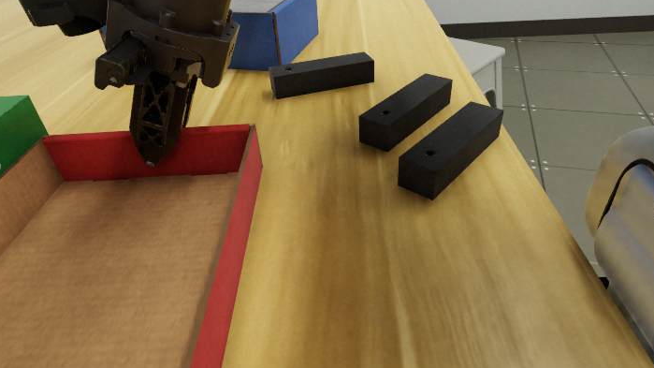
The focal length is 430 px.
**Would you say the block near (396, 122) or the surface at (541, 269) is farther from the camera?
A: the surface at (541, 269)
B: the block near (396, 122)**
B

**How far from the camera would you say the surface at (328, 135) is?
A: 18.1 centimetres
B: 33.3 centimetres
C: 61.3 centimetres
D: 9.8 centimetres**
B

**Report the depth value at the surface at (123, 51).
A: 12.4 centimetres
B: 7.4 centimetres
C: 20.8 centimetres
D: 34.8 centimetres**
C

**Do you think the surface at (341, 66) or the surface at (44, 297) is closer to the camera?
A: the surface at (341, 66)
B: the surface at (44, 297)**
B

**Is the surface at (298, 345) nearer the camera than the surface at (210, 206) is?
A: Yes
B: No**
A

